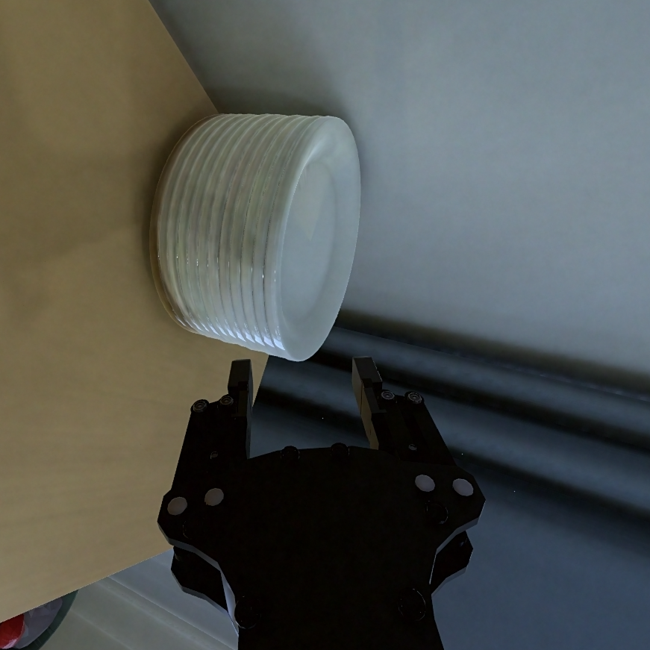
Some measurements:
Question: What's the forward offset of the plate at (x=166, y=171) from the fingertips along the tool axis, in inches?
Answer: Around 6in to go.

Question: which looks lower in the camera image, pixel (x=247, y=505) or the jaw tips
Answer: Pixel (x=247, y=505) is lower in the camera image.

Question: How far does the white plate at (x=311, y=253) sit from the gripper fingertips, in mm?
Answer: Roughly 179mm.

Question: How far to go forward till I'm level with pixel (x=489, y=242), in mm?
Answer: Approx. 274mm.

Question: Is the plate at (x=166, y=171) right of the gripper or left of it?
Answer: For the plate at (x=166, y=171), it's left.

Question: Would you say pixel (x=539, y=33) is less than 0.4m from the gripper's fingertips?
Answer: yes

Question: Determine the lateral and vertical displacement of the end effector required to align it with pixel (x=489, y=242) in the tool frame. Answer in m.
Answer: It's 0.24m to the right and 0.04m down in the gripper's frame.

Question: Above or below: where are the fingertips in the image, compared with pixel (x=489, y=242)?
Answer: The fingertips appear below pixel (x=489, y=242) in the image.

